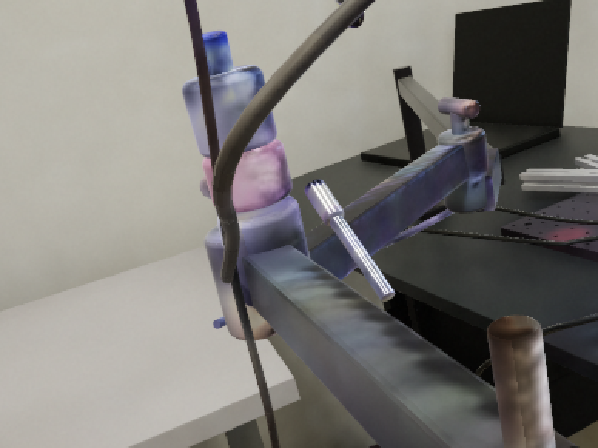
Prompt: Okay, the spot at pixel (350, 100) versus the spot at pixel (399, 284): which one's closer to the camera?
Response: The spot at pixel (399, 284)

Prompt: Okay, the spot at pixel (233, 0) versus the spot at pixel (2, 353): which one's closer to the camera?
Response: The spot at pixel (2, 353)

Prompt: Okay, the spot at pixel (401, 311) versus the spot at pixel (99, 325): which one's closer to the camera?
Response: The spot at pixel (99, 325)

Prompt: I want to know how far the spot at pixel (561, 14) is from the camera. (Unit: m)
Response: About 1.35m

